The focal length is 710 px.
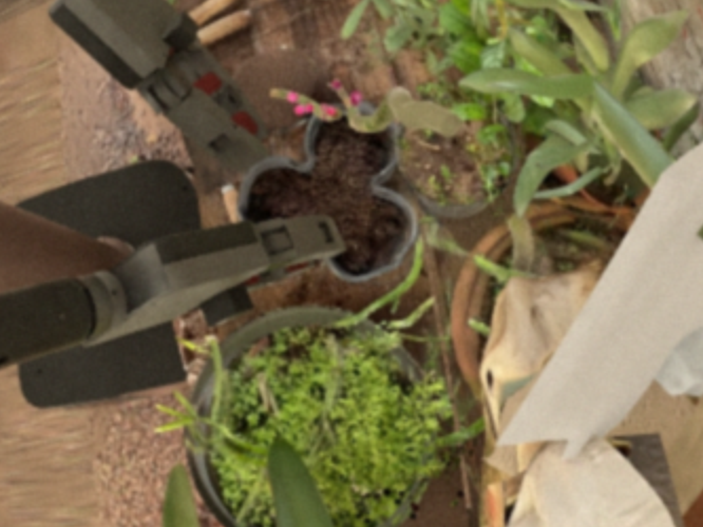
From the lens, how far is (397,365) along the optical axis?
71.7 centimetres

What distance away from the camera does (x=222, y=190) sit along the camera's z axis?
86.5 centimetres

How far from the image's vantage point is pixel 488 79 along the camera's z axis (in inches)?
17.44

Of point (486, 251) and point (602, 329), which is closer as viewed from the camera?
point (602, 329)

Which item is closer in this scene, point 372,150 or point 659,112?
point 659,112

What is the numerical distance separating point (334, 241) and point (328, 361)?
135mm

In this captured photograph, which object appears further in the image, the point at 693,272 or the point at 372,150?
the point at 372,150

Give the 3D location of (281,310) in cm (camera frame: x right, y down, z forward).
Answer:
(-7.1, 4.9, 72.4)

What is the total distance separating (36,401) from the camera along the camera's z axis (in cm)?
140.8

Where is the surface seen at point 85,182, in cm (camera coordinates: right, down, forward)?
(-57.7, -19.0, 147.9)

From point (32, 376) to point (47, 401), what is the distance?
69 millimetres

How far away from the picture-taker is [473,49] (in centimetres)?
68.4

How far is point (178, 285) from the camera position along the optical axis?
48.3cm

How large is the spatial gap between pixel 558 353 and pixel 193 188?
1.20 meters

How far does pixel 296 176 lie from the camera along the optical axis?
32.20 inches

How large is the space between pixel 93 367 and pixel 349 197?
0.85m

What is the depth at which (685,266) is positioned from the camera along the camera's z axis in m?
0.36
